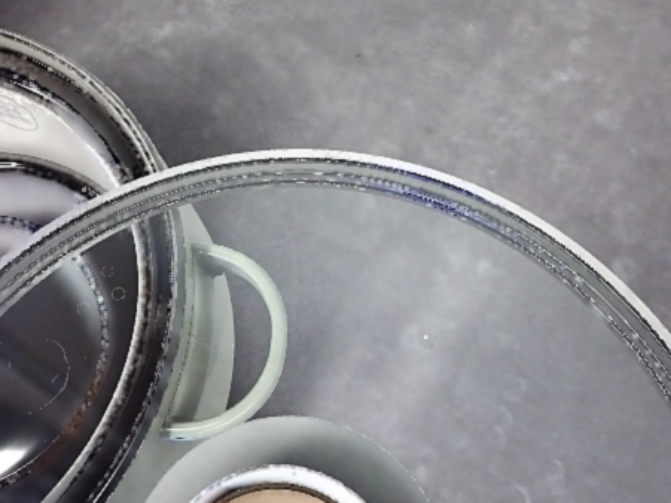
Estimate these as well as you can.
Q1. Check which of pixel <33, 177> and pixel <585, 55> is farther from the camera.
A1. pixel <585, 55>

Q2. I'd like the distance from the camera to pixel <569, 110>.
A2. approx. 0.420 metres

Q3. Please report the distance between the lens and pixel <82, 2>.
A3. approx. 0.443 metres

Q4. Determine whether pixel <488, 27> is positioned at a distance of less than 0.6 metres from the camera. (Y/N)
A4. Y

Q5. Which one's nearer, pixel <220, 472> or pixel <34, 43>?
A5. pixel <220, 472>

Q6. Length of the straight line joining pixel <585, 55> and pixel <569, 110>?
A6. approx. 0.043 metres

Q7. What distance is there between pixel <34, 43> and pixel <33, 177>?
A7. approx. 0.096 metres

